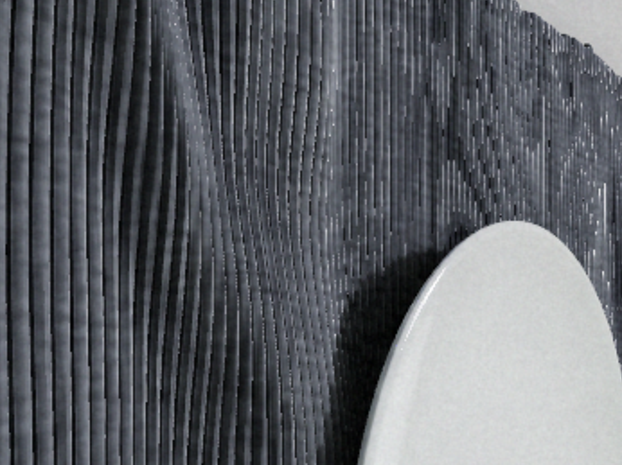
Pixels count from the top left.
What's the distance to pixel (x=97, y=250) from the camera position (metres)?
The camera is 0.11 m from pixel (x=97, y=250).
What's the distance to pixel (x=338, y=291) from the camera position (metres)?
The camera is 0.15 m from pixel (x=338, y=291).
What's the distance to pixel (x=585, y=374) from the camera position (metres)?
The camera is 0.22 m from pixel (x=585, y=374).
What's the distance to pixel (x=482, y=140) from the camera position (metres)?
The camera is 0.21 m from pixel (x=482, y=140).
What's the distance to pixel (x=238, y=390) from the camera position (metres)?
The camera is 0.13 m from pixel (x=238, y=390).
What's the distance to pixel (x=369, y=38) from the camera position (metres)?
The camera is 0.17 m from pixel (x=369, y=38).
